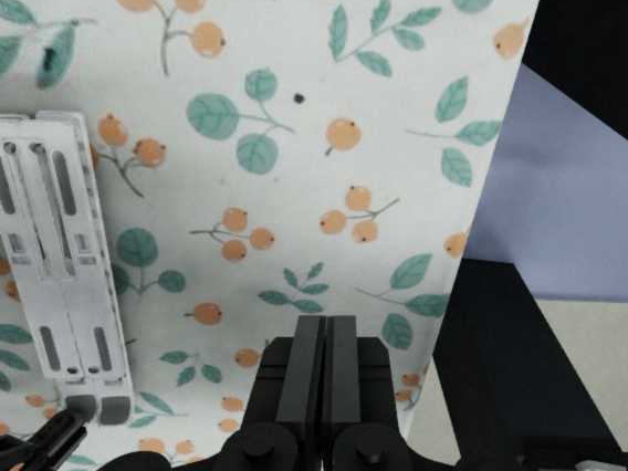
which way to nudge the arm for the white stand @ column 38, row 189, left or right left
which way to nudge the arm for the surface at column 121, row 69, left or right left
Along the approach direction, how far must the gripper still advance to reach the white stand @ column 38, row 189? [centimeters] about 21.5 centimeters
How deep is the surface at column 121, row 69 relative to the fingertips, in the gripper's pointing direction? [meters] about 0.236 meters
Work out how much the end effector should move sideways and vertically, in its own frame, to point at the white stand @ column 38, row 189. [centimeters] left by 19.8 centimeters and down by 2.6 centimeters
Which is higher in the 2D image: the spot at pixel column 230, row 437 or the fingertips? the fingertips
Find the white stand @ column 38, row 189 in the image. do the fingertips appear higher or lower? lower
